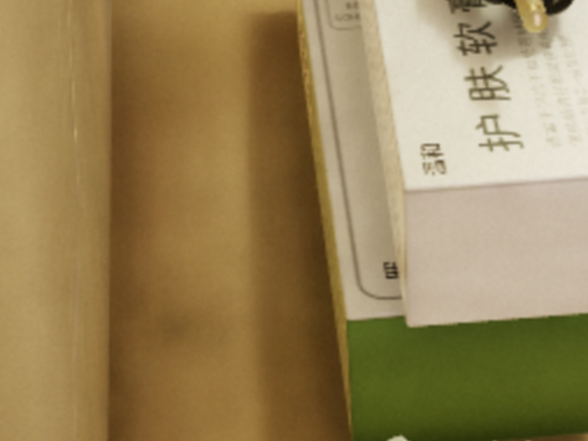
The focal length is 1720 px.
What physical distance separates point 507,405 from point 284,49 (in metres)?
0.115

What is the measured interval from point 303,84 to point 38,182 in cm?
13.8

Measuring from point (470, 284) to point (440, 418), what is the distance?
1.16 inches

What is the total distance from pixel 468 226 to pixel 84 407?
0.057 m

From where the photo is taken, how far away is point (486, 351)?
247 mm

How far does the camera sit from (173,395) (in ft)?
0.885

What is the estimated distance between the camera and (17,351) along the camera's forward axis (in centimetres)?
17.3

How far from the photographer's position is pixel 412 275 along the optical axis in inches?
9.13

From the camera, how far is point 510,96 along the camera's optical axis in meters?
0.237

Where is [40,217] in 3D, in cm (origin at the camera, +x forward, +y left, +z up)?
(20.2, 3.0, 0.0)

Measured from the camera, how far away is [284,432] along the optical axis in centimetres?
26.2

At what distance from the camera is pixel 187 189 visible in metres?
0.311

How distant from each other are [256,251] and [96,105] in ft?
0.123

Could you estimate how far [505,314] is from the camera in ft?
0.778

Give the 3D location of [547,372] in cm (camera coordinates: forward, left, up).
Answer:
(25.0, -3.7, -2.2)

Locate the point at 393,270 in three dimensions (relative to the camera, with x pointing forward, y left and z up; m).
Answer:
(0.248, -0.014, -0.007)

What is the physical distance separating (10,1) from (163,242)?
0.366ft

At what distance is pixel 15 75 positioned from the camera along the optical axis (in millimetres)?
190
